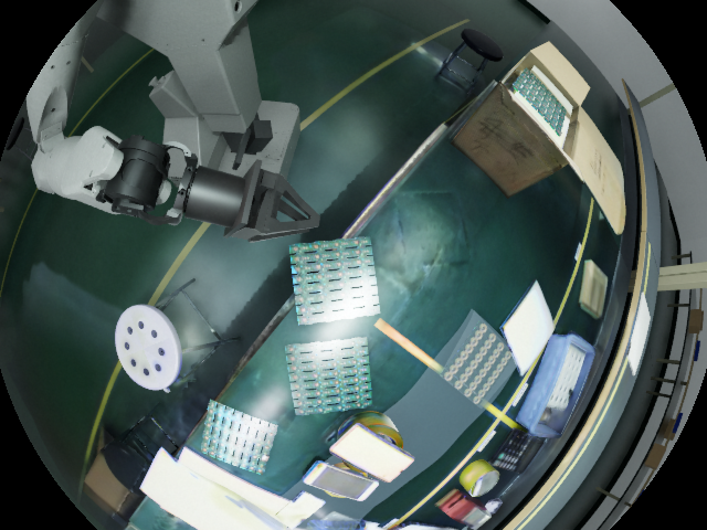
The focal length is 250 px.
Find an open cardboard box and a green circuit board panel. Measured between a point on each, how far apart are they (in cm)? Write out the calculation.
Open cardboard box: pixel (497, 131), depth: about 37.8 cm
Green circuit board panel: pixel (307, 317), depth: about 40.2 cm
Gap in the image plane: about 48.2 cm
Depth gap = 40.2 - 37.8 = 2.4 cm
Distance = sqrt(gap in the image plane^2 + depth gap^2) = sqrt(48.2^2 + 2.4^2) = 48.3 cm
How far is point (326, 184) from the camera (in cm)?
122.9
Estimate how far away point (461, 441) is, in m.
0.427
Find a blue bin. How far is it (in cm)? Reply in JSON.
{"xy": [549, 378], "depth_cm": 42.4}
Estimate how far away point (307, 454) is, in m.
0.379
